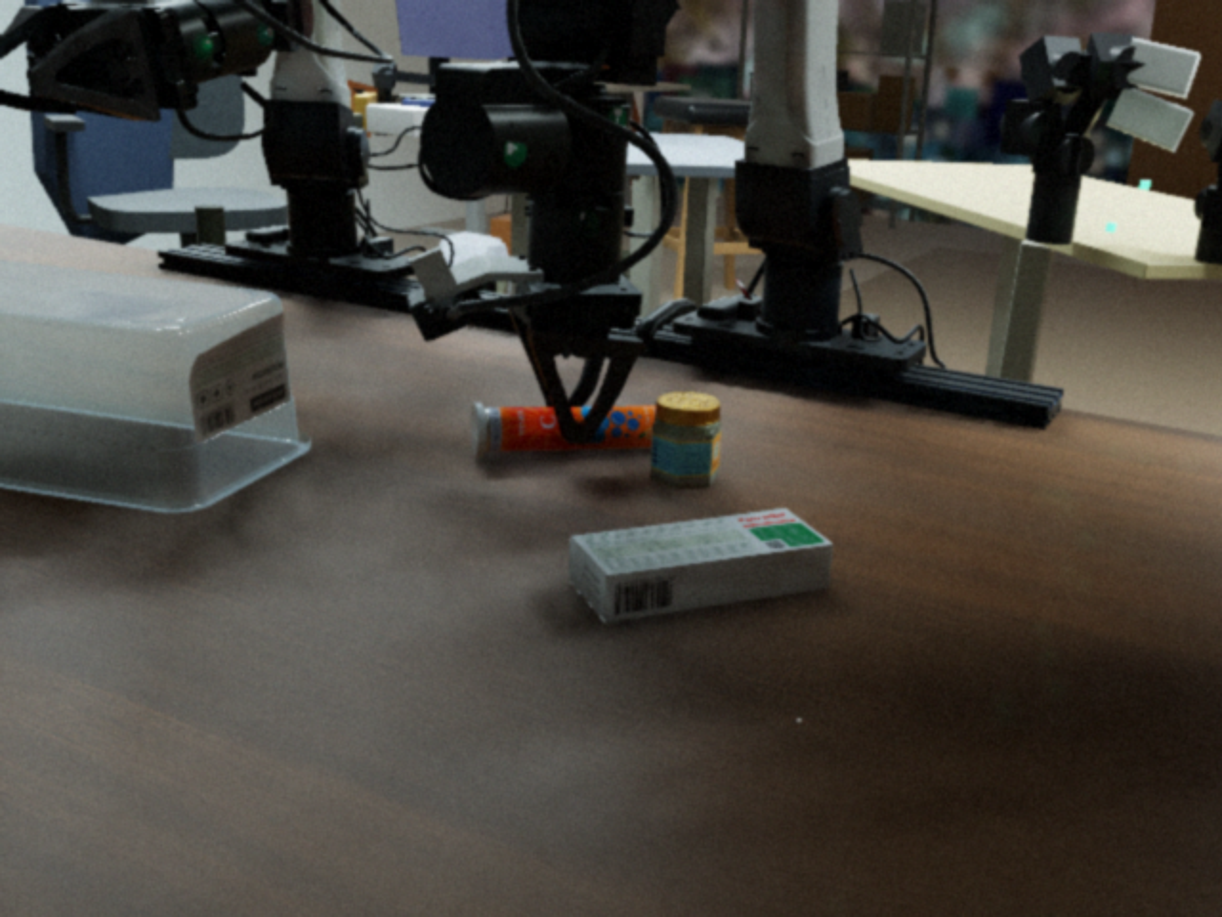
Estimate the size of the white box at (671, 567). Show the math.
Real size ~ 13.1 cm
Opposite edges: (569, 582), (832, 546)
Size in pixels = sqrt((832 - 569)**2 + (582 - 546)**2) = 265 px
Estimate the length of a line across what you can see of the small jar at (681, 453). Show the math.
Real size ~ 4.1 cm
Opposite edges: (651, 451), (719, 456)
Size in pixels = sqrt((719 - 651)**2 + (456 - 451)**2) = 68 px
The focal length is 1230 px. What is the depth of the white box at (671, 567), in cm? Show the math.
Depth = focal length * real size / size in pixels = 1230 * 13.1 / 265 = 60.8 cm
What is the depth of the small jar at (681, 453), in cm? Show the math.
Depth = focal length * real size / size in pixels = 1230 * 4.1 / 68 = 74.2 cm
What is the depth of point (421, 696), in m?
0.502
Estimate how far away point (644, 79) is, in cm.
70.6
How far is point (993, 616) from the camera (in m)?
0.607
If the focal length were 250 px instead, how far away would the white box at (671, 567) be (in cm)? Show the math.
Depth = focal length * real size / size in pixels = 250 * 13.1 / 265 = 12.4 cm
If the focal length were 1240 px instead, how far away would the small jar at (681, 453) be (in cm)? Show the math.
Depth = focal length * real size / size in pixels = 1240 * 4.1 / 68 = 74.8 cm
